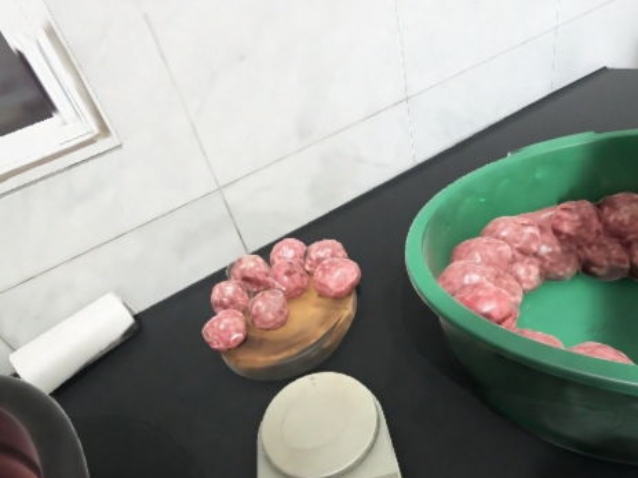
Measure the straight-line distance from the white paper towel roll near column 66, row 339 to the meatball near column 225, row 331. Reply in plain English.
The actual distance between the white paper towel roll near column 66, row 339 and the meatball near column 225, row 331 is close to 308 mm.
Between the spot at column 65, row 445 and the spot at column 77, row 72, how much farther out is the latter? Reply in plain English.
The depth offset of the spot at column 77, row 72 relative to the spot at column 65, row 445 is 395 mm.
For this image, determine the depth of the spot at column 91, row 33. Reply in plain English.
Seen from the camera, the spot at column 91, row 33 lies at a depth of 634 mm.
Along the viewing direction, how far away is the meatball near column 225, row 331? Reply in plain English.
The depth at the meatball near column 225, row 331 is 567 mm.
